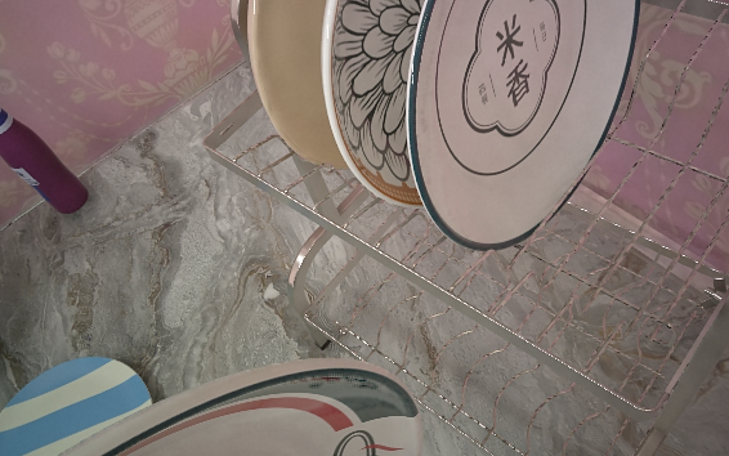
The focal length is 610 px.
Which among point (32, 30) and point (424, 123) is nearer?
point (424, 123)

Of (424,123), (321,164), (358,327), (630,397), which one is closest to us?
(424,123)

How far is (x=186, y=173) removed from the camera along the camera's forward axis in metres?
0.848

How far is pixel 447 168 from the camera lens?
31.7 centimetres

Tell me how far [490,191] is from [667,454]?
0.343m

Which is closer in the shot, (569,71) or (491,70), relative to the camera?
(491,70)

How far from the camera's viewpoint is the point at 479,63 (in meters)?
0.311

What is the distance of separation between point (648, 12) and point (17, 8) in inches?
29.48

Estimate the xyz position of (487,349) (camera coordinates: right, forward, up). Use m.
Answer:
(0.125, 0.618, -0.124)

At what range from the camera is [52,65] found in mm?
853

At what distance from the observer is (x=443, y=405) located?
59.5 cm

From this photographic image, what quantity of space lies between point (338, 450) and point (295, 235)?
0.546 metres

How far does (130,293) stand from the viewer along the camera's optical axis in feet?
2.460

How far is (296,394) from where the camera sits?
0.169 meters

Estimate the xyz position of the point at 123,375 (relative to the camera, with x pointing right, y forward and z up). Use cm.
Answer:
(-26.9, 66.8, -16.4)

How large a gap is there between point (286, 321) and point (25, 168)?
1.299 ft

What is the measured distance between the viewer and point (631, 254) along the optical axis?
646 mm
